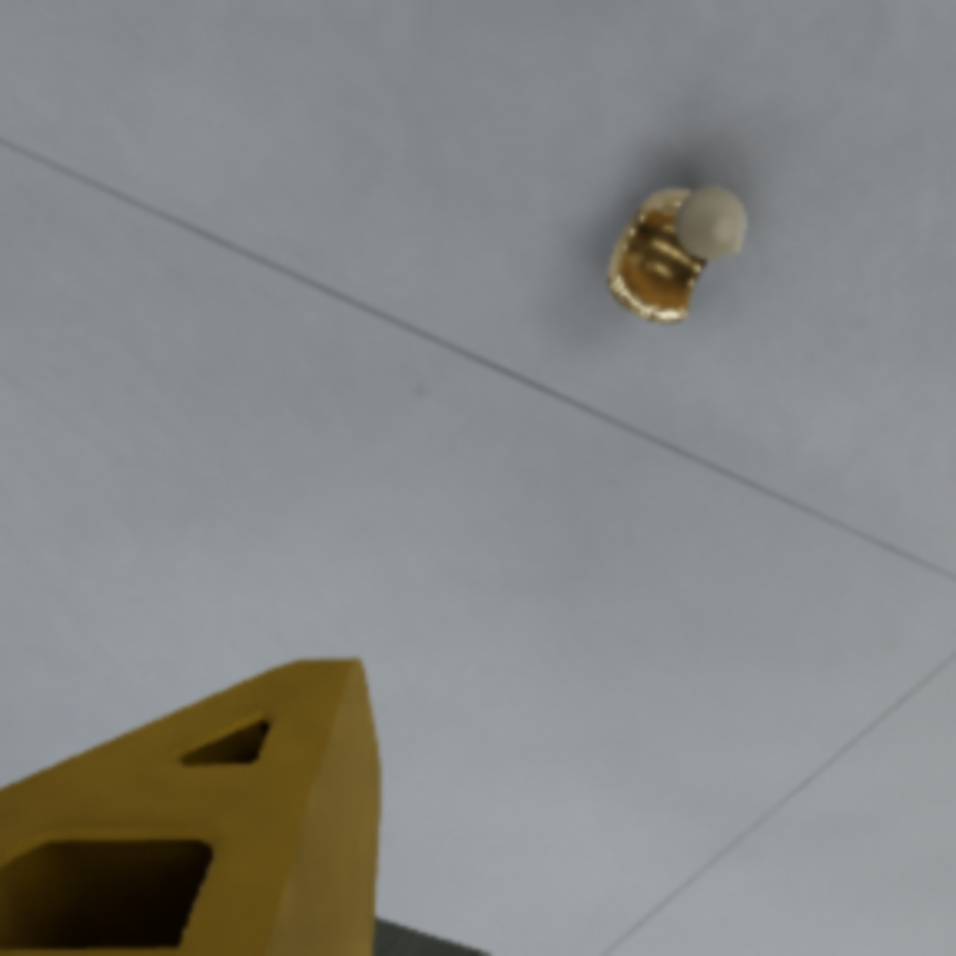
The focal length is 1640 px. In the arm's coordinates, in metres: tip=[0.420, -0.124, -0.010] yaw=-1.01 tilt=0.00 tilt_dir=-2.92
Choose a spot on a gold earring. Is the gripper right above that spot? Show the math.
Gold earring: at (685, 234)
Where the gripper would land: (686, 155)
Error right in the image ≈ 0.001 m
Error up in the image ≈ -0.003 m
Image right, in the arm's axes = (cos(yaw), sin(yaw)) = (cos(-1.01), sin(-1.01)) = (0.532, -0.847)
Image up, in the arm's axes = (-sin(yaw), cos(yaw)) = (0.847, 0.532)
Move = error right × image right + error up × image up = 0.001 × (0.532, -0.847) + (-0.003) × (0.847, 0.532) = (-0.002, -0.002) m
Target = tip + move = (0.420, -0.124) + (-0.002, -0.002) = (0.418, -0.126) m
Distance to move = √((-0.002)² + (-0.002)²) = 0.003 m
Lined up (within 0.02 m)? 0.003 < 0.02, so yes
